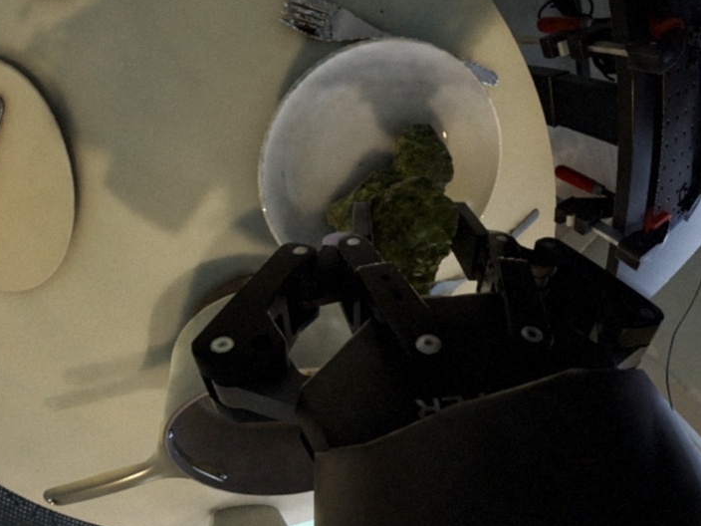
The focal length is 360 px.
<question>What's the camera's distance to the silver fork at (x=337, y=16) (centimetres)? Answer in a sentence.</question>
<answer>I'd say 20.8 centimetres.</answer>
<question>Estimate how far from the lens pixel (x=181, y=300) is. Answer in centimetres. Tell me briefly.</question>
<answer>Roughly 29.4 centimetres.</answer>
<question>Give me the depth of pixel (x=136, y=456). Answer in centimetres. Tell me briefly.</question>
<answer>40.0 centimetres.</answer>
